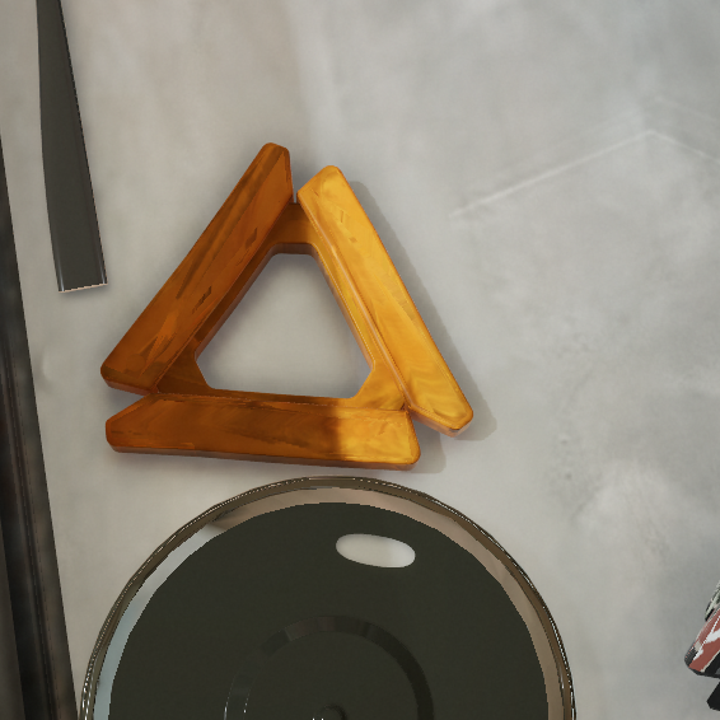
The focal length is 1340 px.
**Question:** The dark gray fork at x=69, y=169 — depth? Spell it out.
**Answer:** three hundred thirty-nine millimetres

**Question:** The dark lid at x=393, y=715 — depth? Spell it out.
**Answer:** three hundred seven millimetres

**Question:** The surface at x=261, y=234 — depth? Spell it out.
**Answer:** three hundred thirty-one millimetres

**Question:** The orange triangular stand at x=369, y=276 — depth? Spell it out.
**Answer:** three hundred twenty-nine millimetres

